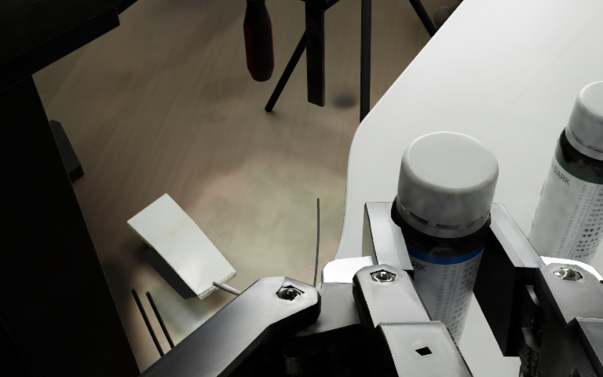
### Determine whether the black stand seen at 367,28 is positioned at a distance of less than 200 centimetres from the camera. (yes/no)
yes

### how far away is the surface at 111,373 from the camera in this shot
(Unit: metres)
0.680 metres

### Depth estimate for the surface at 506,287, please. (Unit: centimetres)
14.3 centimetres

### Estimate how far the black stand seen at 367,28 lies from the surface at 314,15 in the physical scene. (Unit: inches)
20.5 inches

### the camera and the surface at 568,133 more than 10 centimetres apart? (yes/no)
yes

